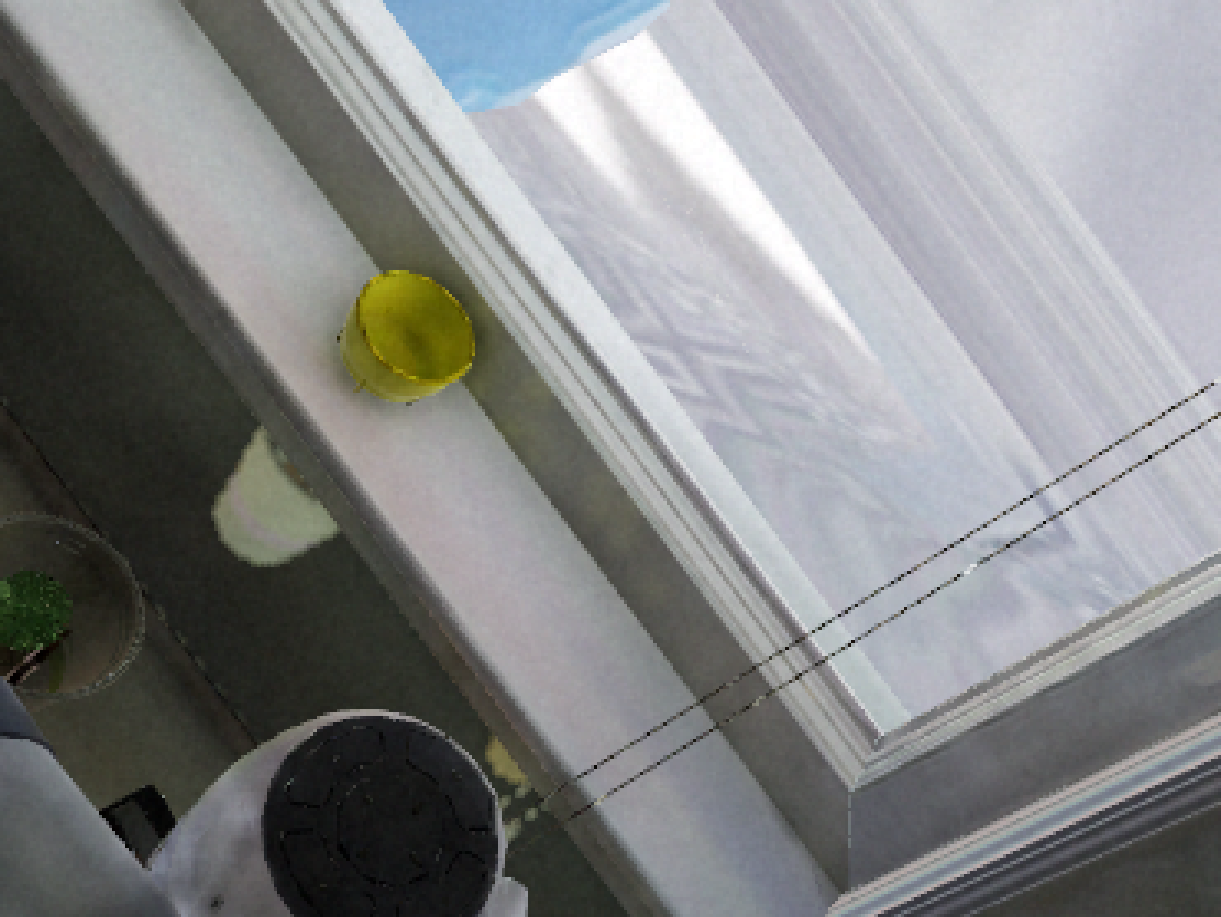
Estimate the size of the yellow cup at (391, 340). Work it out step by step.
Physical span ≈ 6.1 cm
Edge pixels: (343, 365), (460, 306)
Span in the image = √((460 − 343)² + (365 − 306)²) = 131 px
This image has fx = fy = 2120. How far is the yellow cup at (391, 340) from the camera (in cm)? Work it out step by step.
Distance from the camera = focal length × physical span / span in the image = 2120 × 6.1 / 131 = 98.7 cm
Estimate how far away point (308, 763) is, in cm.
57.5
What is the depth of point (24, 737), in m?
0.593
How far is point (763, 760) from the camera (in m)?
1.004
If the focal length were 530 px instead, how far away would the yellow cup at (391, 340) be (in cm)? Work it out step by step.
Distance from the camera = focal length × physical span / span in the image = 530 × 6.1 / 131 = 24.7 cm
